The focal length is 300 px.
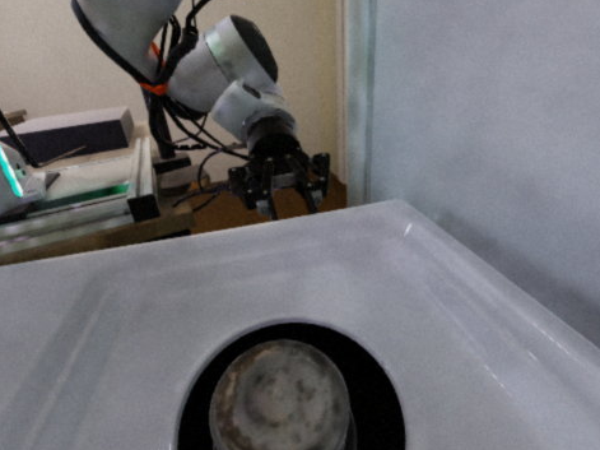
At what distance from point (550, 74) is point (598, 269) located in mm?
109

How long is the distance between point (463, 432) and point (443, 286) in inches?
3.11

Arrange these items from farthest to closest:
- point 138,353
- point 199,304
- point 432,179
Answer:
point 432,179 → point 199,304 → point 138,353

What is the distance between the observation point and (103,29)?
0.257m

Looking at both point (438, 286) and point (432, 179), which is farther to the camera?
point (432, 179)

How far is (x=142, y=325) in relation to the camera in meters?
0.196

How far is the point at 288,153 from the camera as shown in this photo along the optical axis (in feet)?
1.328

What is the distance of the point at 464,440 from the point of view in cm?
13.3

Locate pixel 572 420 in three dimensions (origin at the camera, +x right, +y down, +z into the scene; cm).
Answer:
(10.4, 7.4, 12.7)

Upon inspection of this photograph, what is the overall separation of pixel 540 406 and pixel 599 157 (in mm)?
122

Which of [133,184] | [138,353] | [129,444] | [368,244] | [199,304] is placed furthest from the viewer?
[133,184]

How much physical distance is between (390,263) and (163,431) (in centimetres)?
17.4

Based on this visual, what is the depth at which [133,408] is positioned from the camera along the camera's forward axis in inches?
5.90

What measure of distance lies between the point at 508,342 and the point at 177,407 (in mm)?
162

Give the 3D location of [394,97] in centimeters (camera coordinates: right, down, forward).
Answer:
(9.9, -13.7, 32.1)

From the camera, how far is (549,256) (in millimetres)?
197

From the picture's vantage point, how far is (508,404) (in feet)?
0.471

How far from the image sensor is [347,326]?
183 millimetres

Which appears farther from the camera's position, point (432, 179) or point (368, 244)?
point (432, 179)

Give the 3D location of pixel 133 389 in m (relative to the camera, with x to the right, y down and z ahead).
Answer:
(-0.088, 0.085, 0.158)

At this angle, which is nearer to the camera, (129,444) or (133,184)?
(129,444)

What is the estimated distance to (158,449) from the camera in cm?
13.4

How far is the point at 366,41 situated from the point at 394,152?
14.0 cm
